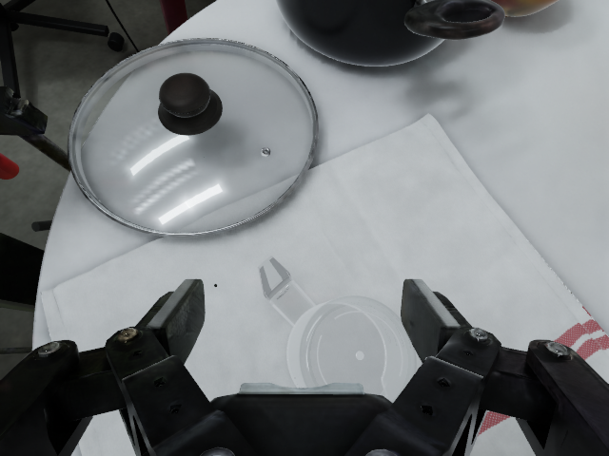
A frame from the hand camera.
(1) How much distance separates the camera from the glass pot lid at 160,105?
Solution: 0.303m
(2) distance camera pixel 400,10
Solution: 0.302m
(3) Which is more close to camera, pixel 521,161 or pixel 521,272?
Solution: pixel 521,272
(4) Please report the distance between the lens and pixel 34,327.
Solution: 0.259m
(5) Depth to pixel 294,268, please.
Solution: 0.285m
(6) Give an estimate of the distance between pixel 294,268 and the glass pot lid at 160,105.
Solution: 0.199m
